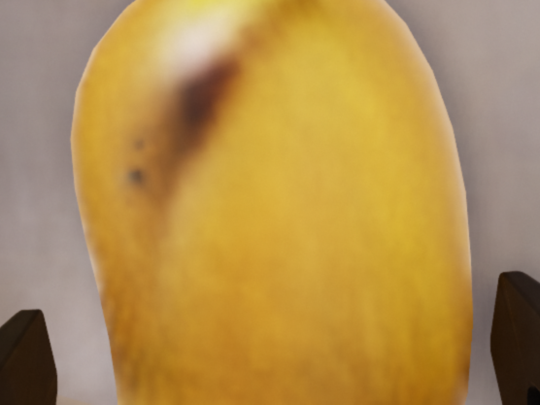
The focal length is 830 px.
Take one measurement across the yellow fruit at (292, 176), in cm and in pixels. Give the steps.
True span ≈ 4.3 cm
Edges: (74, 176), (462, 176)
Apparent span = 462 - 74 = 388 px
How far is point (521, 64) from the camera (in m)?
0.115
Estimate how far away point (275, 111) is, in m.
0.083
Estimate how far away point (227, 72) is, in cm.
8.4
